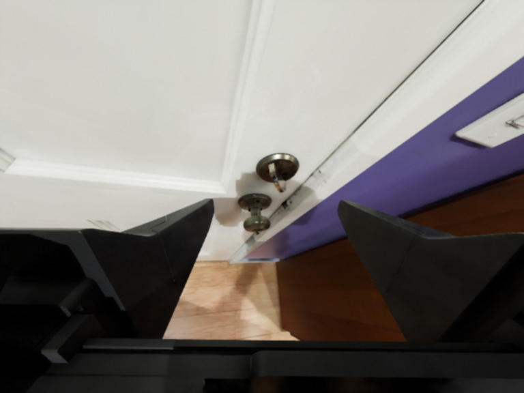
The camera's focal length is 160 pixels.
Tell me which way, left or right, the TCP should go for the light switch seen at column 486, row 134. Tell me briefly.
Right, that's it.
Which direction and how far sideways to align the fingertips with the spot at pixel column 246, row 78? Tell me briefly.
2 centimeters left, roughly.
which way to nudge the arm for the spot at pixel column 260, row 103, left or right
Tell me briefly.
Going by the photo, left.
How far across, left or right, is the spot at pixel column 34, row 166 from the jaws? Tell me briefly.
Best guess: 31 centimeters left.
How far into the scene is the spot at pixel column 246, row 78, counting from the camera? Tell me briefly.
About 14 centimeters.
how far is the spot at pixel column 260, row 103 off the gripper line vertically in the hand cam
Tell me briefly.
Around 7 centimeters up, I think.
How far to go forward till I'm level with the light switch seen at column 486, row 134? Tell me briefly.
11 centimeters more.
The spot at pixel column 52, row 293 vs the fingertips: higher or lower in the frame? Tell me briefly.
The spot at pixel column 52, row 293 is lower in the frame.
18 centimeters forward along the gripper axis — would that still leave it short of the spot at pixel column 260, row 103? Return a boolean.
False
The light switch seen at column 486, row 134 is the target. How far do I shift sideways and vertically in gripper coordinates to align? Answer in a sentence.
It's 26 centimeters right and 4 centimeters up.
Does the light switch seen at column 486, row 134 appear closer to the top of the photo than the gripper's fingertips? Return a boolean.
True.
